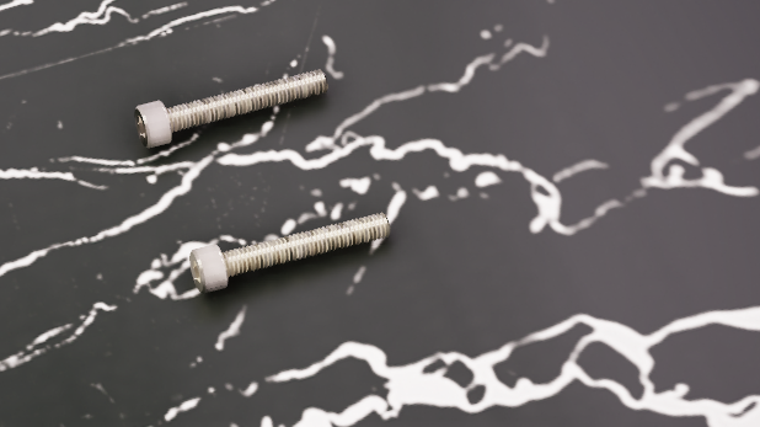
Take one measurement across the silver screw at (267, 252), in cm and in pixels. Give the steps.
Actual size ≈ 4.6 cm
Endpoints: (191, 273), (388, 220)
Apparent size = √((388 − 191)² + (273 − 220)²) = 204 px
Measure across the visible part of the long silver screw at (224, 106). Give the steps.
Actual size ≈ 4.6 cm
Endpoints: (136, 128), (326, 81)
Apparent size = √((326 − 136)² + (128 − 81)²) = 196 px
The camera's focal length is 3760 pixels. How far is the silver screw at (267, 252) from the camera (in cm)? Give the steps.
Distance = focal length × actual size / apparent size = 3760 × 4.6 / 204 = 84.8 cm
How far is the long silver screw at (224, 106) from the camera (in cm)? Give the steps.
Distance = focal length × actual size / apparent size = 3760 × 4.6 / 196 = 88.2 cm
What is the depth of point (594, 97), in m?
0.885
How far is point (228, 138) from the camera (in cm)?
88.2
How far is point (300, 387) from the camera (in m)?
0.830
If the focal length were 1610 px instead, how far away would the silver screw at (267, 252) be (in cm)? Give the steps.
Distance = focal length × actual size / apparent size = 1610 × 4.6 / 204 = 36.3 cm
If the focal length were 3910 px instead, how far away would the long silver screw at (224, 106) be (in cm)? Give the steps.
Distance = focal length × actual size / apparent size = 3910 × 4.6 / 196 = 91.8 cm
